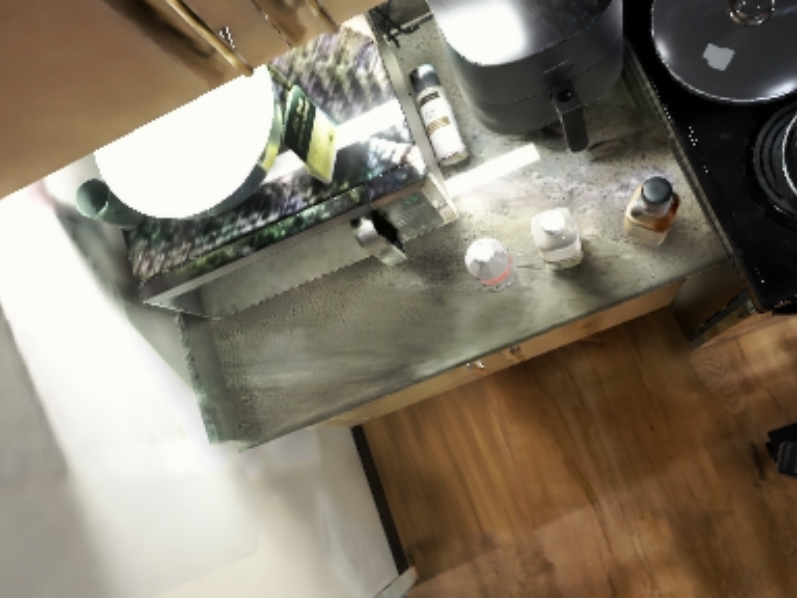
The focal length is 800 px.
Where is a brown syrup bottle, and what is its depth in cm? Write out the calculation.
Position in the image: (648, 225)
Endpoints: (627, 206), (672, 221)
Span in the image = √((672 - 627)² + (221 - 206)²) = 47 px
Actual span ≈ 6.5 cm
Distance = focal length · actual span / span in the image = 800 · 6.5 / 47 = 110.6 cm
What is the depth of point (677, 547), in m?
1.987
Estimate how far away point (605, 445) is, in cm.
206.9
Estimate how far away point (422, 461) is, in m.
2.204
